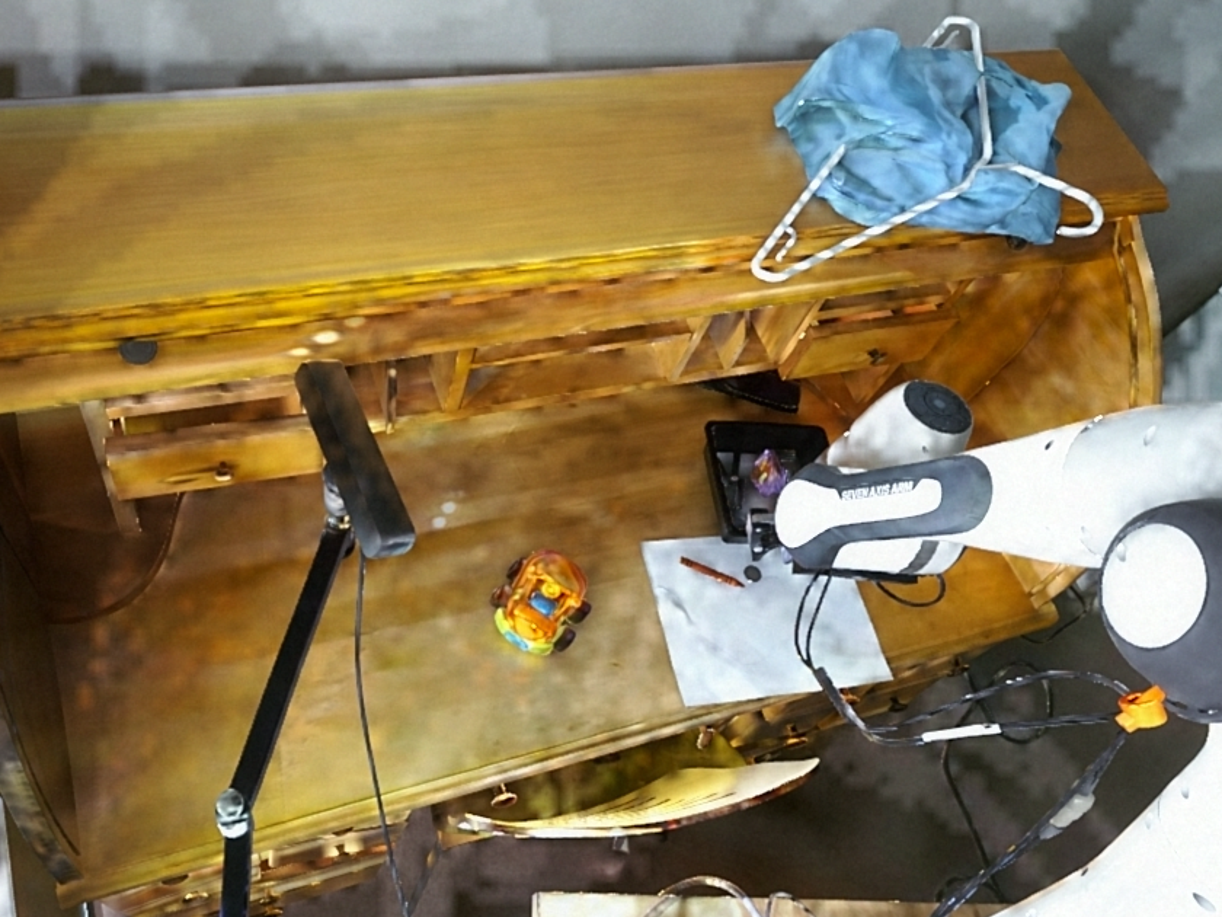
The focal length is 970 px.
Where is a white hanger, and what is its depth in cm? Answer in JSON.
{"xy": [982, 102], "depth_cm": 95.6}
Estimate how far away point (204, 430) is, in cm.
91.0
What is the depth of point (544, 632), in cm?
108.6
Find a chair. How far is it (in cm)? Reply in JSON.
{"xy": [694, 799], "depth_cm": 116.1}
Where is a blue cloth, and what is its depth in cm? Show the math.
Position in the image: (898, 157)
Endpoints: (777, 103), (1057, 172)
Size in the image = sqrt((1057 - 777)^2 + (172 - 103)^2) = 288 px
Real size: about 29.7 cm
Depth = focal length * real size / size in the image = 970 * 29.7 / 288 = 100.0 cm
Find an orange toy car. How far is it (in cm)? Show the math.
Position in the image: (531, 593)
Endpoints: (515, 644), (570, 560)
Size in the image = sqrt((570 - 515)^2 + (644 - 560)^2) = 100 px
Real size: about 11.9 cm
Depth = focal length * real size / size in the image = 970 * 11.9 / 100 = 115.4 cm
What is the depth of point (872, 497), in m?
0.82
